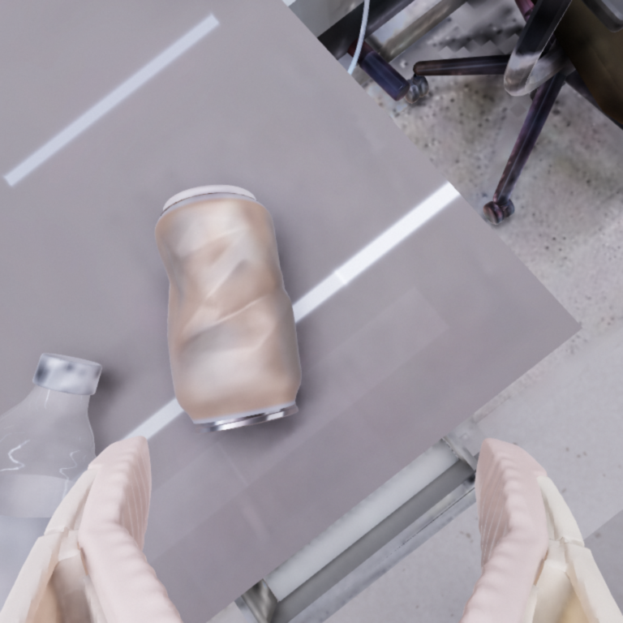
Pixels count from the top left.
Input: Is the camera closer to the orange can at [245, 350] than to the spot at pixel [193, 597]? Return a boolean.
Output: True
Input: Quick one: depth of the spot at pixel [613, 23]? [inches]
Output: 18.6 inches
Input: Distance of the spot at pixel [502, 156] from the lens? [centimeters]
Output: 115.3 centimeters
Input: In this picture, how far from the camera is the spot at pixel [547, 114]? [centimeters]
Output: 101.4 centimeters
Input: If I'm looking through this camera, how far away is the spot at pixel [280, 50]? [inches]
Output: 11.5 inches
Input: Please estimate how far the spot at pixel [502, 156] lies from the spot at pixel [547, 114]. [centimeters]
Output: 15.4 centimeters
